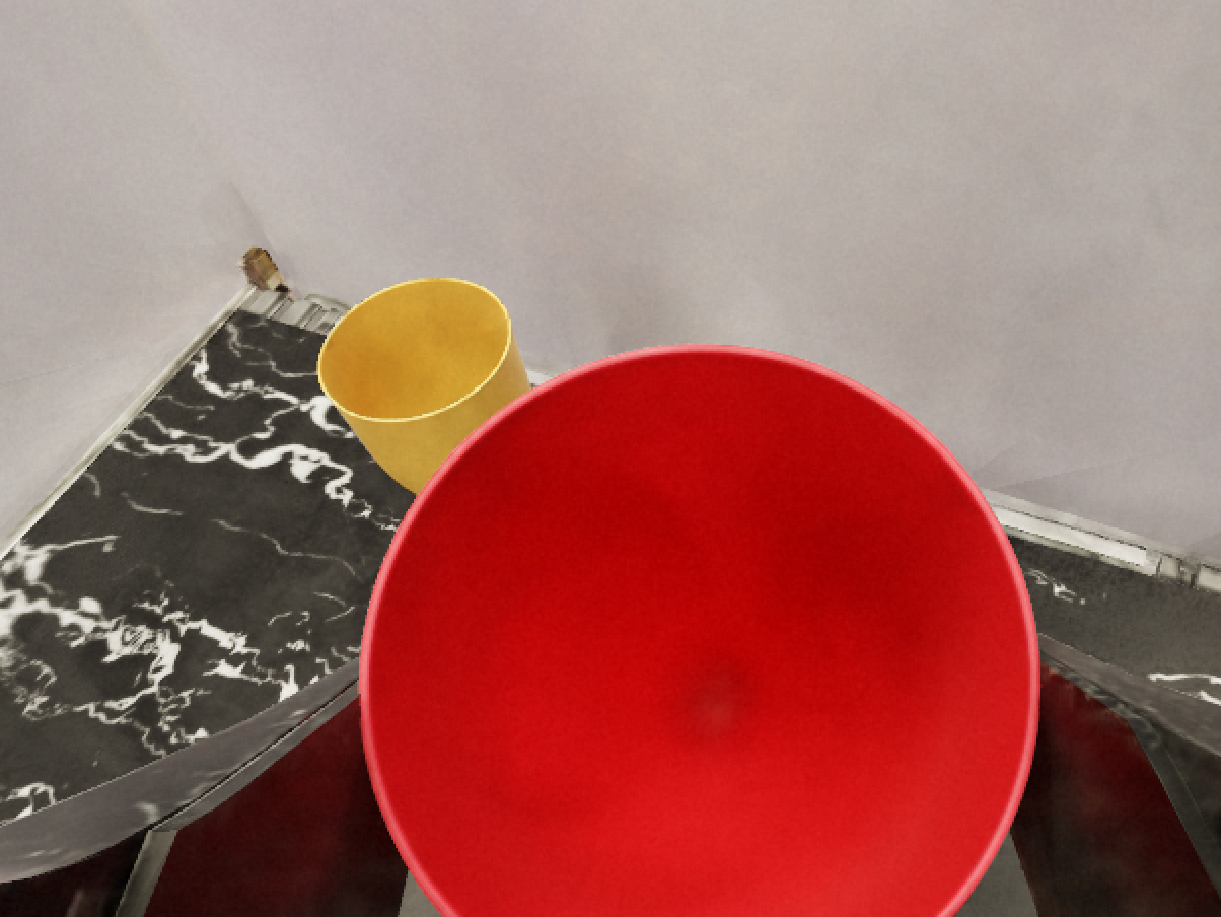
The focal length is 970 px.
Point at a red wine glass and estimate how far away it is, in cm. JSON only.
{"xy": [826, 636], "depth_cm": 19.9}
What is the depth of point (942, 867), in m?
0.123
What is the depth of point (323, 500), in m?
0.585
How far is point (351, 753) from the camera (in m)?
0.115
